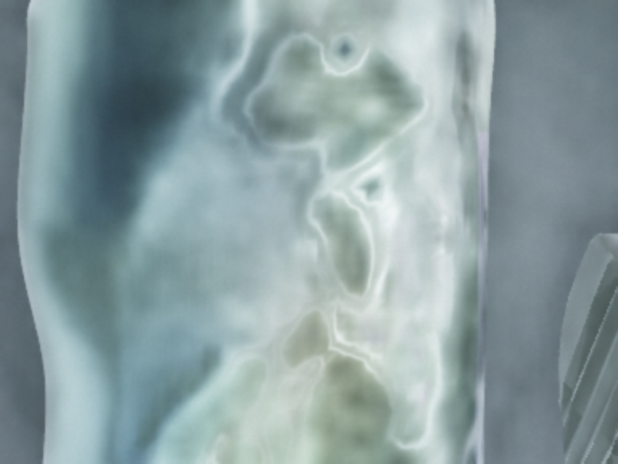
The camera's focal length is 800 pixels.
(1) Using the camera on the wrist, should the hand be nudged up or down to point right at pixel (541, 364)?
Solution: down
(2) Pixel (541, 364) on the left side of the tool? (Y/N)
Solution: N
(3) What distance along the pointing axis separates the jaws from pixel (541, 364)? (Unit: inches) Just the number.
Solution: 0.3
